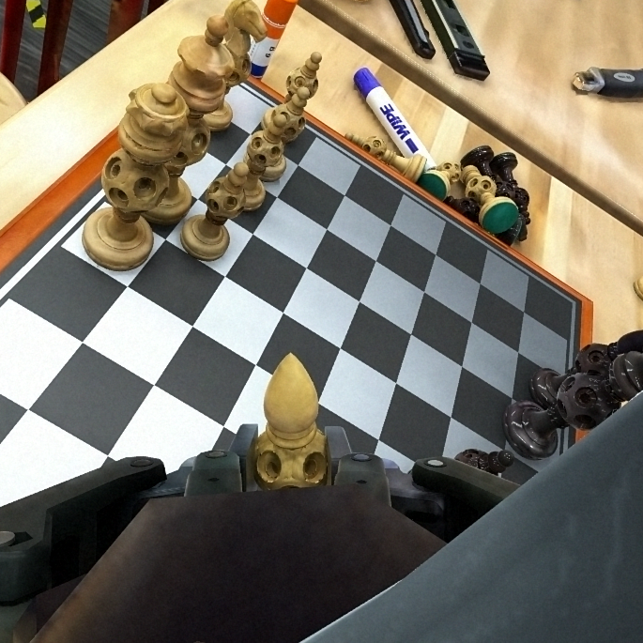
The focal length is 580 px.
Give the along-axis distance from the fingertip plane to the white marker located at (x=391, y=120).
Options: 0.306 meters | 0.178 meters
0.306 meters

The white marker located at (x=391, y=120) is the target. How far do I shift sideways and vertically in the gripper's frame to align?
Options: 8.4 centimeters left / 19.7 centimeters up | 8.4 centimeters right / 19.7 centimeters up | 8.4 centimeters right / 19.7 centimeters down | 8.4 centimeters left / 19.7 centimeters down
8.4 centimeters right / 19.7 centimeters up

